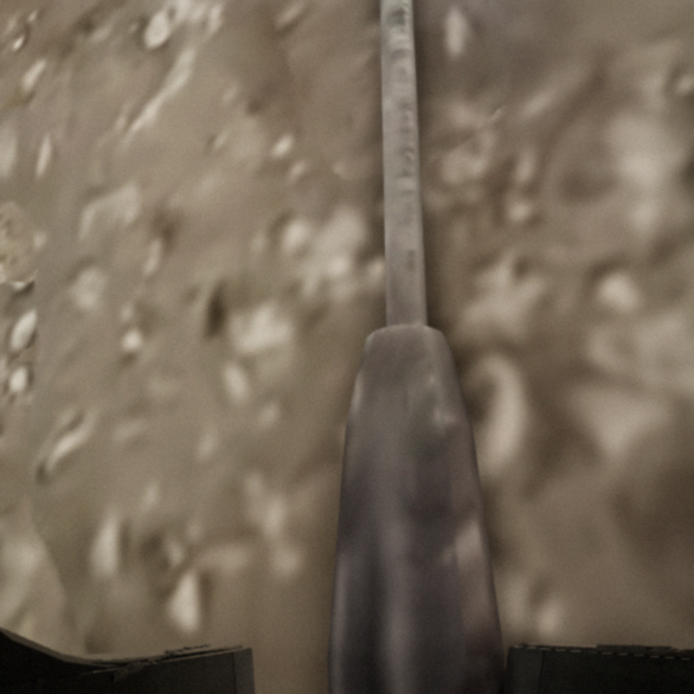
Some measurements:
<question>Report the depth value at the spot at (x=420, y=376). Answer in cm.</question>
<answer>~11.5 centimetres</answer>
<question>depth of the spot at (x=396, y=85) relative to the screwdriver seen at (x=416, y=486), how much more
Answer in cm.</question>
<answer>~4.4 centimetres</answer>
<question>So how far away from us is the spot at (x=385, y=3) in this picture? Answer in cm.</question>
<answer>~16.1 centimetres</answer>
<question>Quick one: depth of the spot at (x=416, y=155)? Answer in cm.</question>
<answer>~14.4 centimetres</answer>
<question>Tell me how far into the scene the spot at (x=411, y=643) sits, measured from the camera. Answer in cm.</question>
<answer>~9.6 centimetres</answer>
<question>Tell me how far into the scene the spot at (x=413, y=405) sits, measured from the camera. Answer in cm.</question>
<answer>~11.2 centimetres</answer>
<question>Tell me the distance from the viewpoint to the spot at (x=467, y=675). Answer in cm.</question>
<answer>~9.5 centimetres</answer>
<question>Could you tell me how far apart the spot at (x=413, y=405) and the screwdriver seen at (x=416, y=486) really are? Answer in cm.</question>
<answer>~1.4 centimetres</answer>
